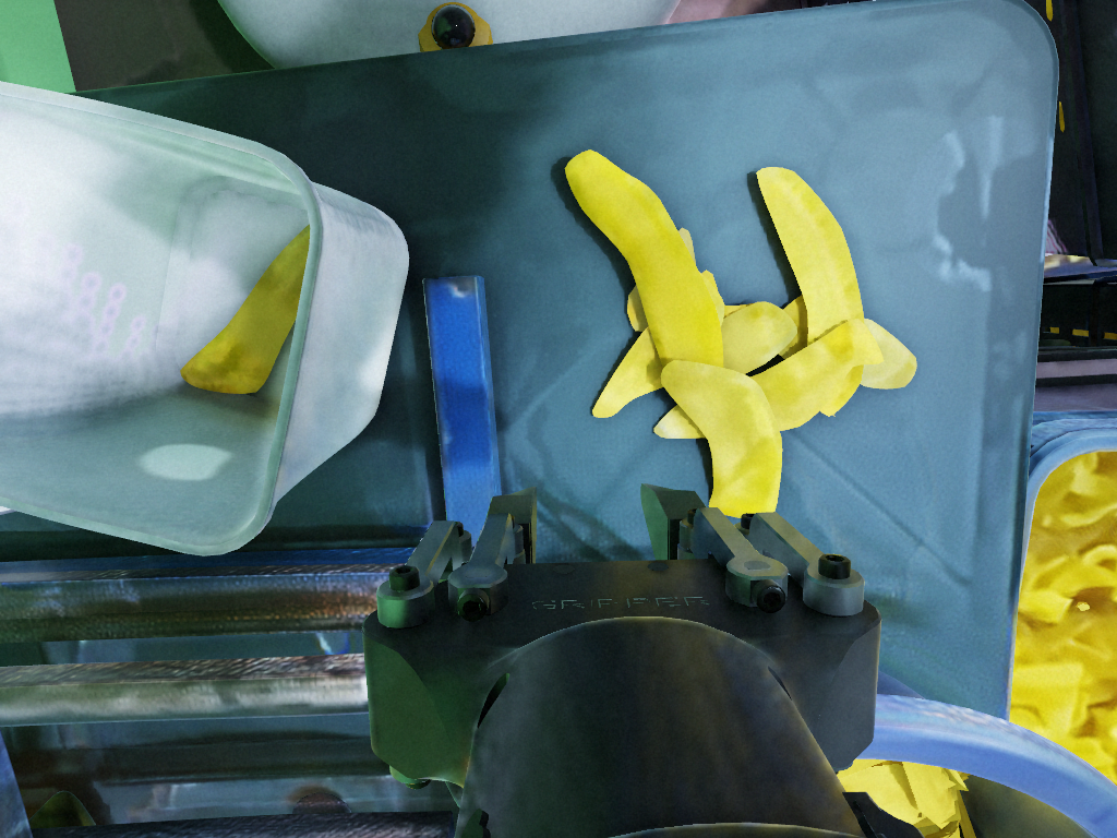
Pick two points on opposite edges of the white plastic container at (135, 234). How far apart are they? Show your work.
Actual span ≈ 13.3 cm
Edges: (124, 537), (214, 130)
Span in the image = √((214 − 124)² + (537 − 130)²) = 417 px
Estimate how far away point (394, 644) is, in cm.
11.0
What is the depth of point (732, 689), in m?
0.077
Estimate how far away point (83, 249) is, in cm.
26.8
